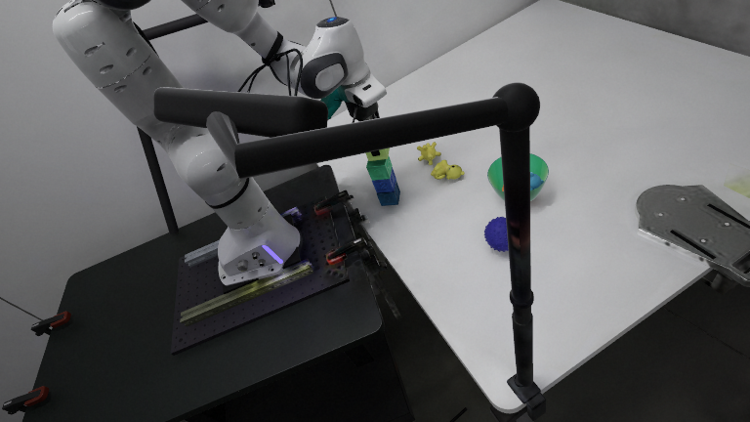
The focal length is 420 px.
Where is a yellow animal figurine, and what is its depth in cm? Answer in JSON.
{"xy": [451, 169], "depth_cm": 121.7}
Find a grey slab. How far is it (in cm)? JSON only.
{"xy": [670, 216], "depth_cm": 94.4}
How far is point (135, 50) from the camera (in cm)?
65.7
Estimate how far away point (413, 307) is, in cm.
184.0
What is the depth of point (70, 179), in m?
1.344
